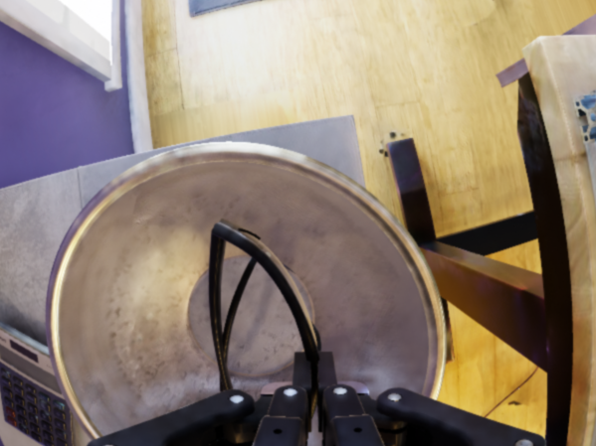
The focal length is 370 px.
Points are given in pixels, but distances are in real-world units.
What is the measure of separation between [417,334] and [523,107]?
0.838ft

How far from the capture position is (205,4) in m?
0.97

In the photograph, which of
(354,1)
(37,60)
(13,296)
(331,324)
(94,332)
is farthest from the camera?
(354,1)

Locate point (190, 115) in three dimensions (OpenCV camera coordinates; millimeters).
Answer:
(-315, -310, 1004)

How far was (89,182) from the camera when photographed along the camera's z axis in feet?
0.85

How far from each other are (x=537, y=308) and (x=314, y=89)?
0.83 meters

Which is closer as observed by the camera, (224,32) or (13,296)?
(13,296)

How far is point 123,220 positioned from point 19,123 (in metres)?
0.49

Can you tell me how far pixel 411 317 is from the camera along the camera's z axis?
0.17m

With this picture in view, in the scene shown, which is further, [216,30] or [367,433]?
[216,30]

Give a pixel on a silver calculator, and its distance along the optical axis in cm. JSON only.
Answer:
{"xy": [48, 422], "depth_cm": 26.4}

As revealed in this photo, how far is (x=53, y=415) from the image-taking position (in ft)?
0.86

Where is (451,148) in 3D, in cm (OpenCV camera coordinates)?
(44.8, -21.5, 98.9)

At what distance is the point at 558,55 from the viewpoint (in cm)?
22.1

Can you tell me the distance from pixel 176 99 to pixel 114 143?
0.881 ft

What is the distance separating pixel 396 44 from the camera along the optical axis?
38.36 inches

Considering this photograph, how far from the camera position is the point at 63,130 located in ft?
1.96

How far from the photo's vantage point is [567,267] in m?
0.27
